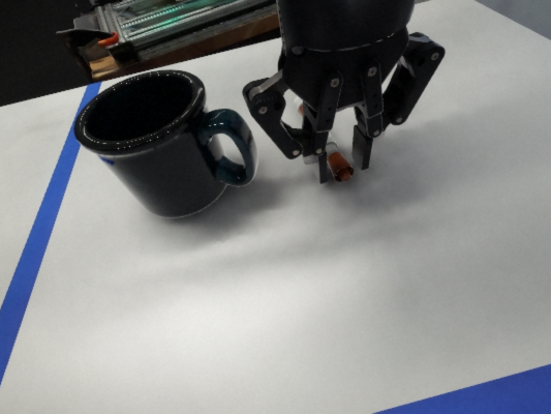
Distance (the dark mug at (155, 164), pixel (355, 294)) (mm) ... 174
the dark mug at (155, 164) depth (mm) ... 219
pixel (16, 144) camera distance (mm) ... 398
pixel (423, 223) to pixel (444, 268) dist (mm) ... 40
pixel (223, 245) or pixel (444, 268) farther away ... pixel (223, 245)
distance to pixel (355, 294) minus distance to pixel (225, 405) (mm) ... 27
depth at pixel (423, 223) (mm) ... 233
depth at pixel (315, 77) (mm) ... 181
